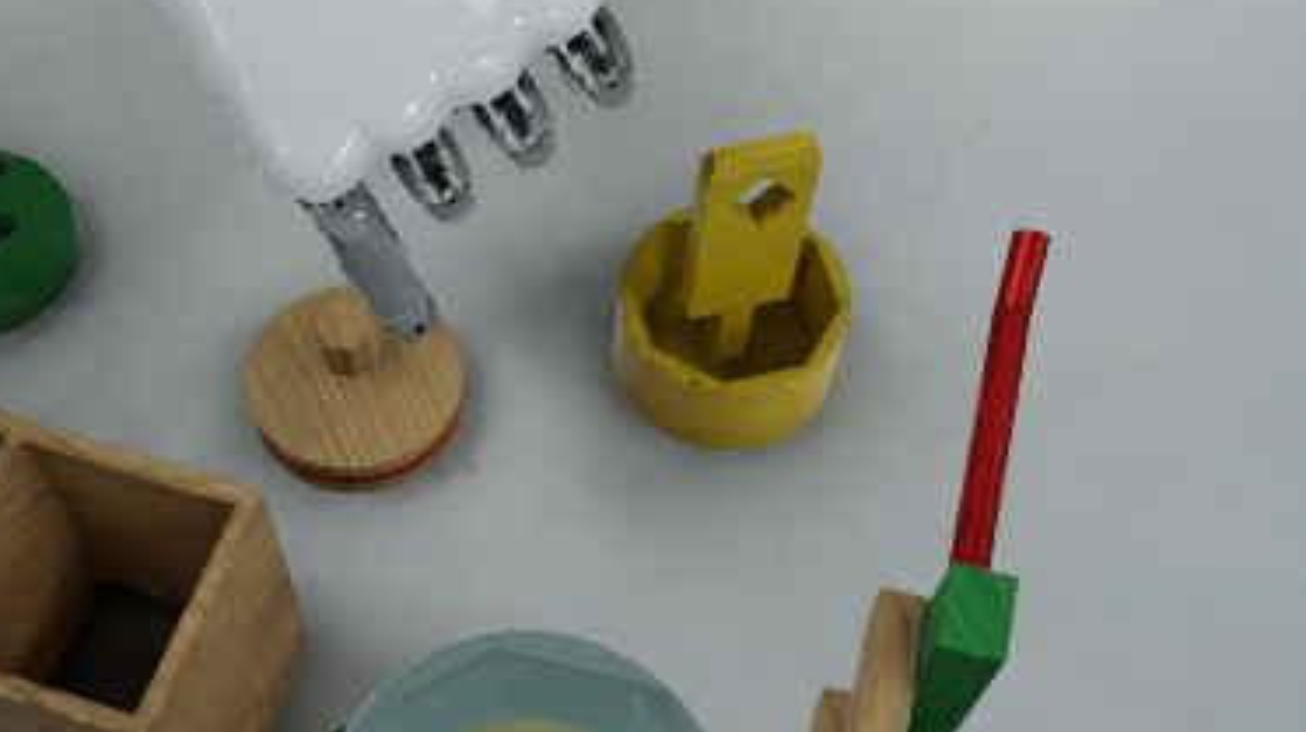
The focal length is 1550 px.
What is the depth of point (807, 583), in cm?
43.7
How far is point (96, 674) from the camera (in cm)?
41.6
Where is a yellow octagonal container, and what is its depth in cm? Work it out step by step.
Pixel: (768, 292)
Endpoints: (616, 322), (847, 276)
Apparent size = sqrt((847 - 616)**2 + (322 - 276)**2) = 236 px
Actual size ~ 6.8 cm
Distance from the camera = focal length * actual size / apparent size = 1550 * 6.8 / 236 = 44.7 cm
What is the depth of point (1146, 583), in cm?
43.8
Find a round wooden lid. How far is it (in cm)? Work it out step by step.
Pixel: (362, 397)
Endpoints: (249, 355), (458, 430)
Apparent size = sqrt((458 - 249)**2 + (430 - 355)**2) = 222 px
Actual size ~ 6.4 cm
Distance from the camera = focal length * actual size / apparent size = 1550 * 6.4 / 222 = 44.7 cm
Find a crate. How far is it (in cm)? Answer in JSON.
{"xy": [152, 583], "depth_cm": 41.7}
